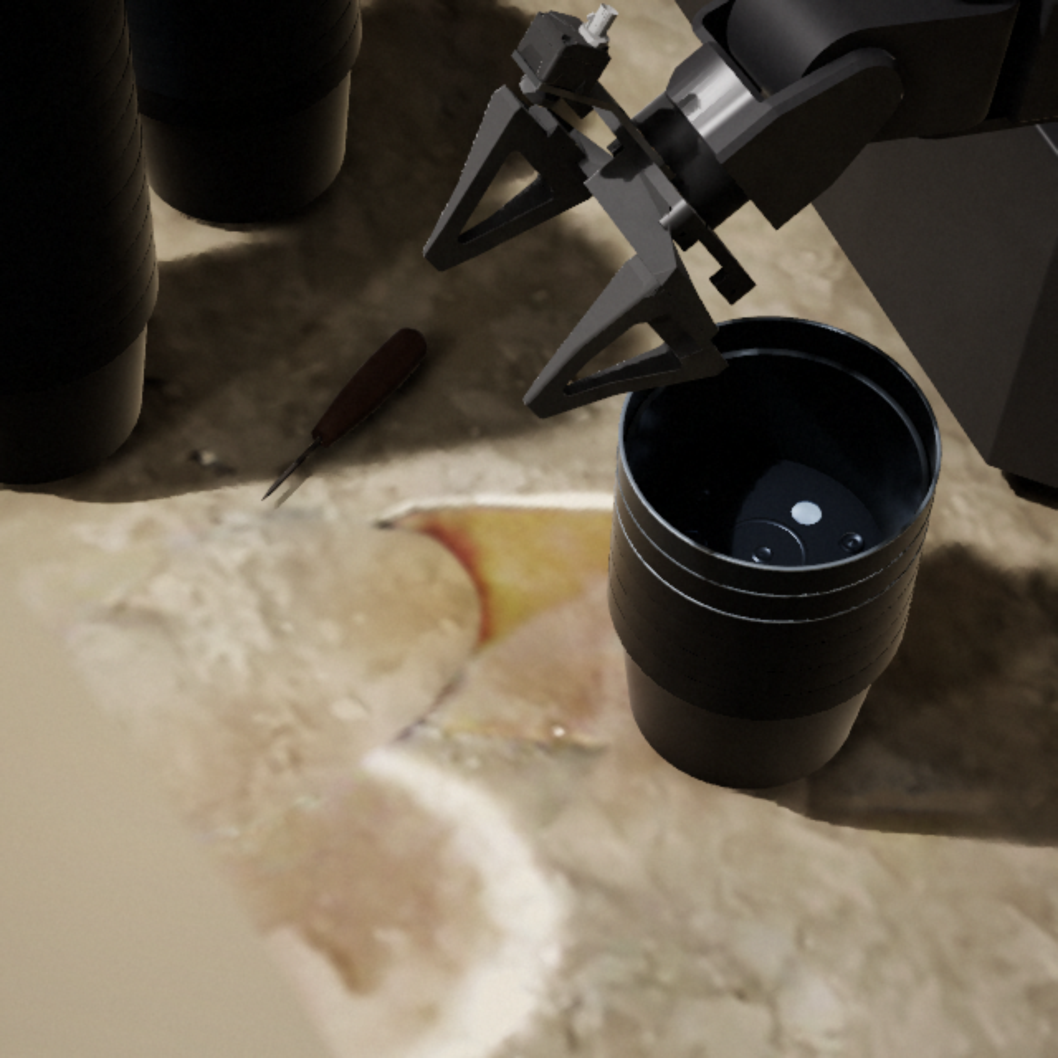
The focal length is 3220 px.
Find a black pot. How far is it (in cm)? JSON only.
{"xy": [749, 475], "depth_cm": 151.2}
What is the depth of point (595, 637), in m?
1.595
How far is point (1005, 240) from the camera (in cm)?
156.5
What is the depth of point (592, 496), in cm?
165.1
